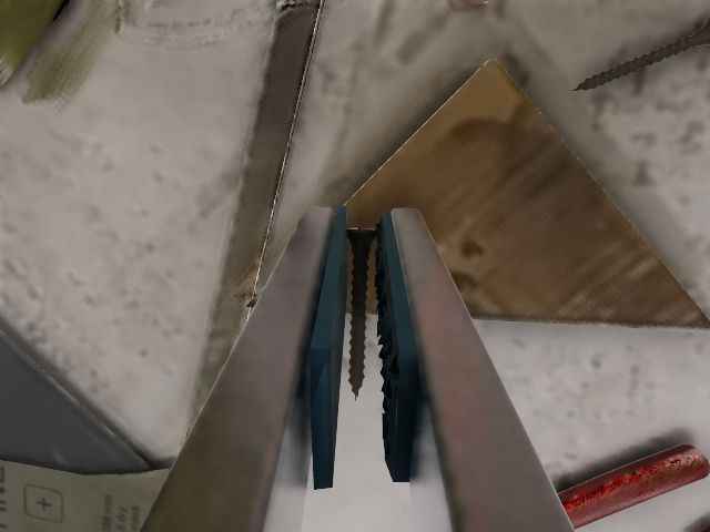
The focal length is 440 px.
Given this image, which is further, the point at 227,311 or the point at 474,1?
the point at 227,311

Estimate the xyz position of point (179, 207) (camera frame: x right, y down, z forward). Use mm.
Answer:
(-58, -19, 145)

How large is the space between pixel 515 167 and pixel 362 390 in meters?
0.090

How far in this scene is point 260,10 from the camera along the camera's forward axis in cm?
12.9

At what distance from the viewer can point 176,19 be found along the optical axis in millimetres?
131

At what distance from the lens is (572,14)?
0.406 ft

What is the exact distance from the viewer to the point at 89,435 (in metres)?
0.163

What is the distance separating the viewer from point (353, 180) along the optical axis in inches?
5.47

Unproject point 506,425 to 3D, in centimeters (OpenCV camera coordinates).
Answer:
(1.2, 1.3, 3.6)

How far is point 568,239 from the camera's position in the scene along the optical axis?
0.121 metres

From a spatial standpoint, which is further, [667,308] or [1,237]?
[1,237]

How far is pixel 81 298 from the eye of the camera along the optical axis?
15.5cm

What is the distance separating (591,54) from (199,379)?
16.3 cm

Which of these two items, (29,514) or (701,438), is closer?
(701,438)

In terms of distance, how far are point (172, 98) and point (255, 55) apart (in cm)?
2.9

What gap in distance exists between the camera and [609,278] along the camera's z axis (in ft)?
0.404
